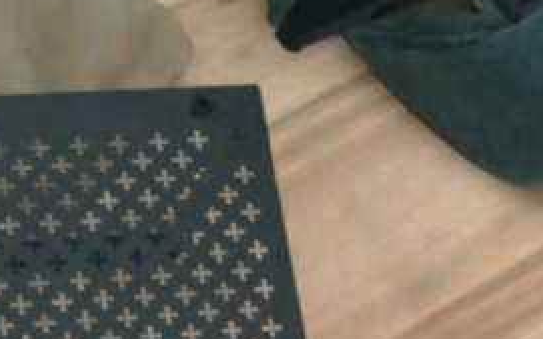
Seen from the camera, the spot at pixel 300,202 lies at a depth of 1.21 meters.
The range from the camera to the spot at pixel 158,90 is 1.06 meters.
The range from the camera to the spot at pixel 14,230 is 1.02 meters.
